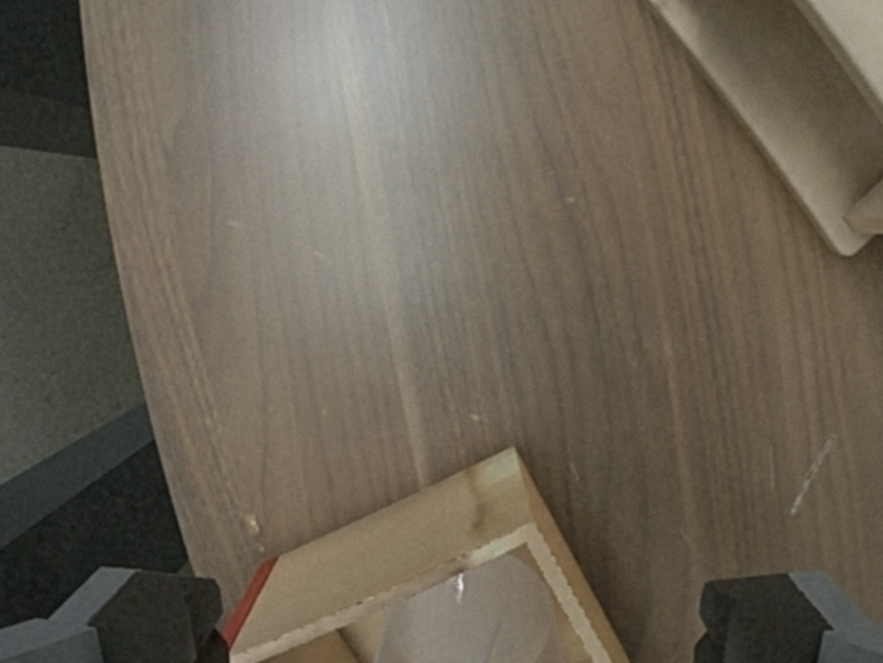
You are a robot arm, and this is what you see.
- claw alignment to the spot at pixel (532,81): 2.4 cm to the right, 10.1 cm up
- lateral correction for the spot at pixel (711,577): 10.4 cm to the right
- tool tip to the spot at pixel (532,81) along axis: 22.1 cm
